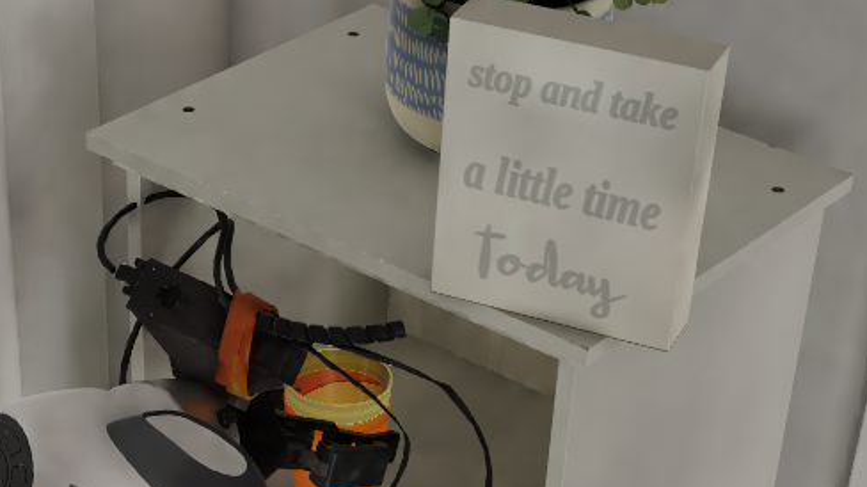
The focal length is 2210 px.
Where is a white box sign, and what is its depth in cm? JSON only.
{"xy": [590, 98], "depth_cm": 119.8}
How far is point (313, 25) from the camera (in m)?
1.747
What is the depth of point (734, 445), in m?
1.526
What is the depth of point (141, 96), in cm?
175.4
